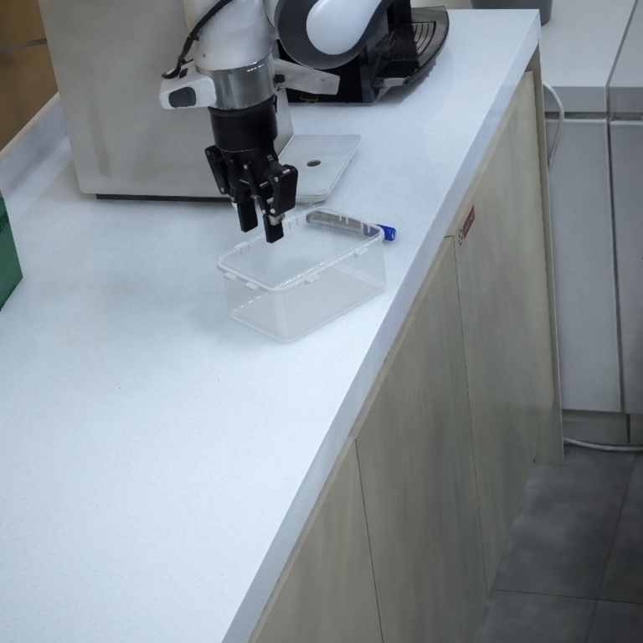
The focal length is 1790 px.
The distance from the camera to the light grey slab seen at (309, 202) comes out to two hundred thirty centimetres.
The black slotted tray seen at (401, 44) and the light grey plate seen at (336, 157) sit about thirty-three centimetres from each other.
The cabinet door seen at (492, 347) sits two hundred sixty-four centimetres from the camera.
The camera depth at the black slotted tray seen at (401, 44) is two hundred sixty-three centimetres.
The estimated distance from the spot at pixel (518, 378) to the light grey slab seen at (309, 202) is sixty-seven centimetres.
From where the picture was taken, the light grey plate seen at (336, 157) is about two hundred thirty-seven centimetres away.
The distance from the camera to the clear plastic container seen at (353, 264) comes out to two hundred four centimetres.
